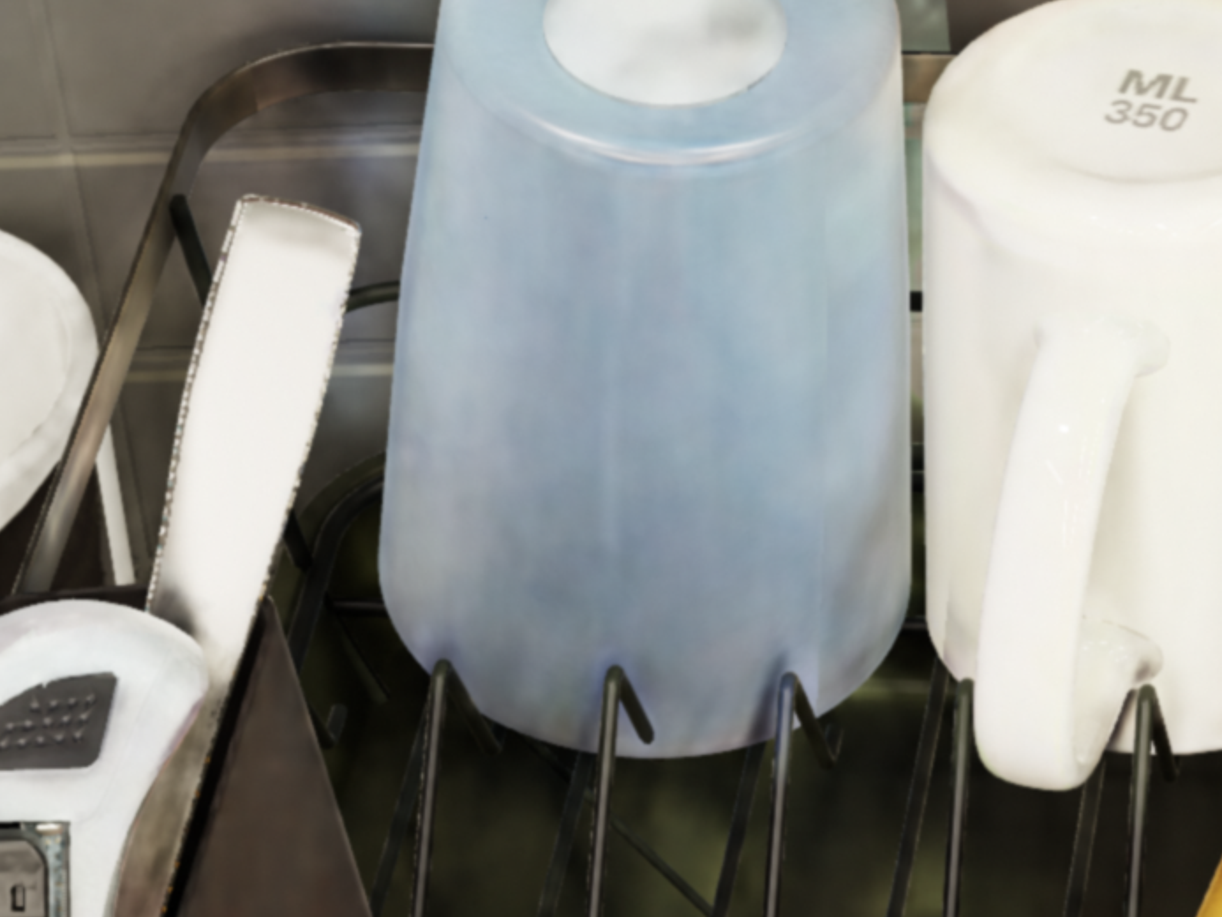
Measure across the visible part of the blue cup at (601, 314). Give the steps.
Physical span ≈ 8.0 cm
Edges: (398, 314), (909, 314)
Apparent span = 909 - 398 = 511 px
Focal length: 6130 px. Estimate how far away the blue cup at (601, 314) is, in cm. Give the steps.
Distance = focal length * physical span / apparent span = 6130 * 8.0 / 511 = 96.0 cm
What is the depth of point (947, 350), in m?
0.95
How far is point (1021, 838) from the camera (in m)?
1.01
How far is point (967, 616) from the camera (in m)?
0.97
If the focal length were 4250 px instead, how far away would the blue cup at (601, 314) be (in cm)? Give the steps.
Distance = focal length * physical span / apparent span = 4250 * 8.0 / 511 = 66.5 cm
